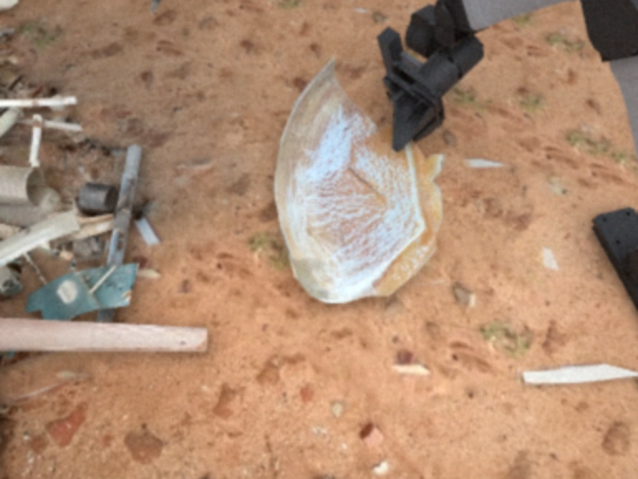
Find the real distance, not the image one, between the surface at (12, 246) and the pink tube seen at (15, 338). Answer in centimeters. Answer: 10.6 centimeters.
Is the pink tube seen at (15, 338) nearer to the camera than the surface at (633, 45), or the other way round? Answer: The surface at (633, 45).
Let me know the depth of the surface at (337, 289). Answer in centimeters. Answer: 67.0 centimeters.
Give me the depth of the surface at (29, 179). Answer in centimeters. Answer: 77.5 centimeters.
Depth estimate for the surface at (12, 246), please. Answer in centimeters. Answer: 61.0 centimeters.
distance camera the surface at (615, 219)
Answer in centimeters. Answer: 74.5 centimeters.
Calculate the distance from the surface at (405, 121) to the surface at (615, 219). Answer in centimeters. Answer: 34.8 centimeters.
